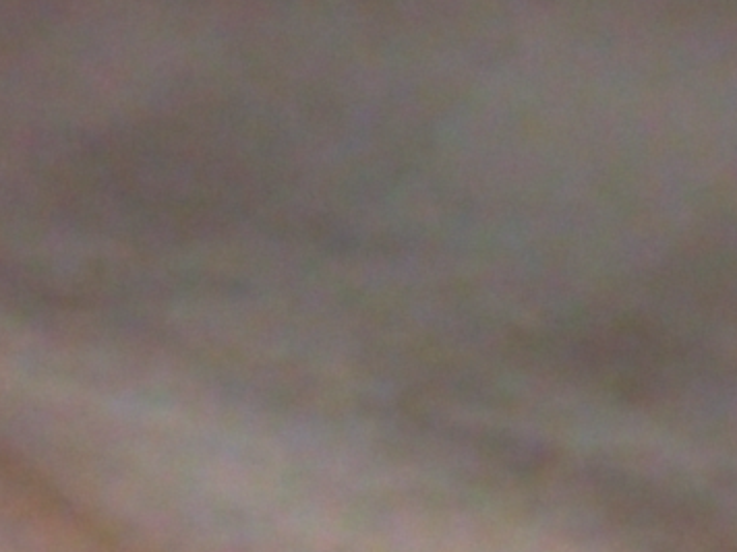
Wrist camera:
- Tell me: the spot at <688, 325> or the spot at <164, 420>, which is nearer the camera?
- The spot at <688, 325>
- Depth ordering question: the spot at <288, 536> in front of the spot at <655, 278> relative to the camera?
- No
- I want to know how far the spot at <19, 381> is from the camera. Use m.
- 0.093 m
- Find the distance between the spot at <504, 317> and the camera. Use m.
- 0.072 m
- What depth does the camera see the spot at <727, 460> at? Use m.
- 0.080 m
